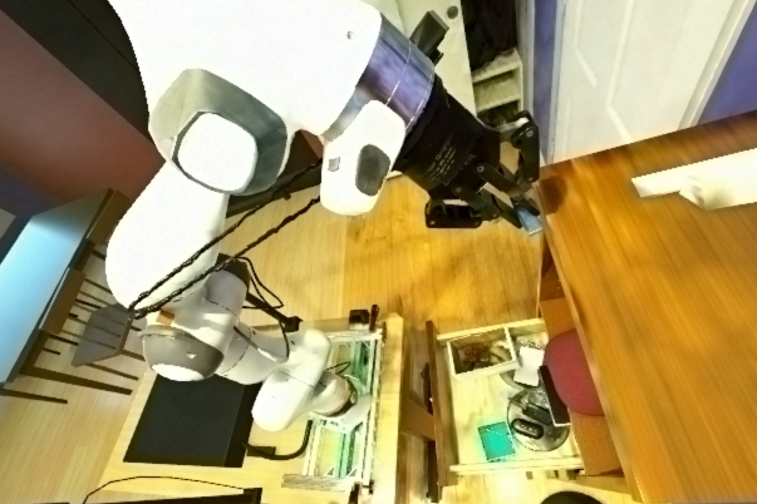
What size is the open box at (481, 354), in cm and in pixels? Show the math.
Real size ≈ 14.6 cm
Endpoints: (450, 362), (514, 346)
Size in the image = √((514 - 450)² + (362 - 346)²) = 66 px
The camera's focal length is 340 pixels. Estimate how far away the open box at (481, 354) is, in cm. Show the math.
Depth = focal length · real size / size in the image = 340 · 14.6 / 66 = 75.2 cm
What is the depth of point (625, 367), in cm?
29.9
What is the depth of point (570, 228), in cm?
37.8
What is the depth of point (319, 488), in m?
1.01
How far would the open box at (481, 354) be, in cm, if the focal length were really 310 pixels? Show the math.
Depth = focal length · real size / size in the image = 310 · 14.6 / 66 = 68.6 cm
